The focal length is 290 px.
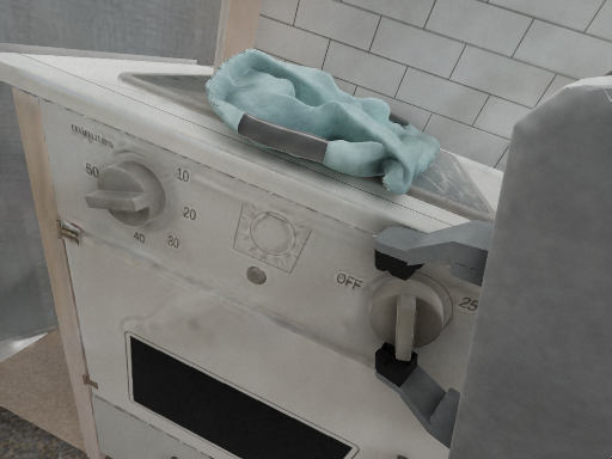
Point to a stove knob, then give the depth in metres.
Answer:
(135, 184), 0.159 metres

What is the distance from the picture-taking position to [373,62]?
13.55 inches

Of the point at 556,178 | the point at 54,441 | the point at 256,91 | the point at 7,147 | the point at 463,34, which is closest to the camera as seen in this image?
the point at 556,178

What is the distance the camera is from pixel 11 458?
1.323ft

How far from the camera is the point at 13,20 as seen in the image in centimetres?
31.6

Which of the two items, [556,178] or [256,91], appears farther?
[256,91]

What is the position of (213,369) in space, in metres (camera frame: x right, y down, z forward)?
(-0.073, 0.111, 0.233)

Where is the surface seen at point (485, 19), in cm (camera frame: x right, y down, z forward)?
(18.4, -21.5, 30.0)

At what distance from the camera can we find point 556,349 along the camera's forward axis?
0.080m

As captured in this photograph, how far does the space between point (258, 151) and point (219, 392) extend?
0.663 feet

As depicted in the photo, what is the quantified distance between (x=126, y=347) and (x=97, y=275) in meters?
0.076

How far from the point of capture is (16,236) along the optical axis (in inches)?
16.92

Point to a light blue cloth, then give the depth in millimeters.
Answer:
(352,135), 168 millimeters

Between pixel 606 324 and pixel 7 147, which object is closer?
pixel 606 324

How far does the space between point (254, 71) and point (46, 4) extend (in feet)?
1.043

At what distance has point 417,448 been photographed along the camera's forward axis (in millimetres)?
201

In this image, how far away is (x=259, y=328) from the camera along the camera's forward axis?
19.5 centimetres

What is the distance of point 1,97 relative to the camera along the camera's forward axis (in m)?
0.342
